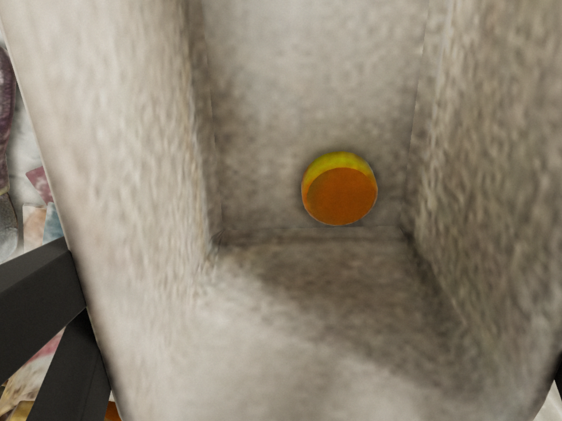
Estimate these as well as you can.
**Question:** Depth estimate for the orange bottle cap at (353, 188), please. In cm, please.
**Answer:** 12.4 cm

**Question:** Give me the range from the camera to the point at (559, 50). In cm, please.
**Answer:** 7.5 cm

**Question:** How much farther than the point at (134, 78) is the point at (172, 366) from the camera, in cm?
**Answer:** 2.4 cm

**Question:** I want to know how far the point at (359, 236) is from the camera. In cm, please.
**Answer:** 13.8 cm

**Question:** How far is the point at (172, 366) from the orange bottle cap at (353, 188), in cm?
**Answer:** 5.6 cm

